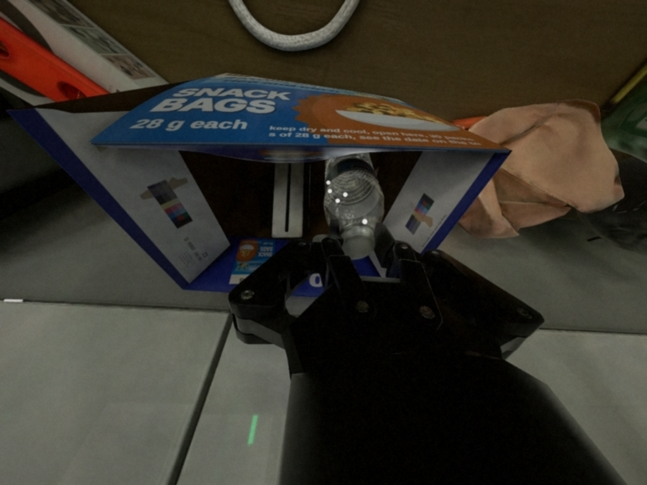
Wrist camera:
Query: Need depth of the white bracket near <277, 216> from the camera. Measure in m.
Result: 0.270 meters
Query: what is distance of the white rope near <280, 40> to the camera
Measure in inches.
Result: 9.1 inches
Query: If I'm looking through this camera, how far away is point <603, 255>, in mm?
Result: 419 millimeters
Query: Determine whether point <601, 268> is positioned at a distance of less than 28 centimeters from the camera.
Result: no
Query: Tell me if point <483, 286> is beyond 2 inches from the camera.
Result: yes
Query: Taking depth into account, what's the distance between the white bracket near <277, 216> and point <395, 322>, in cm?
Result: 22.4 centimeters
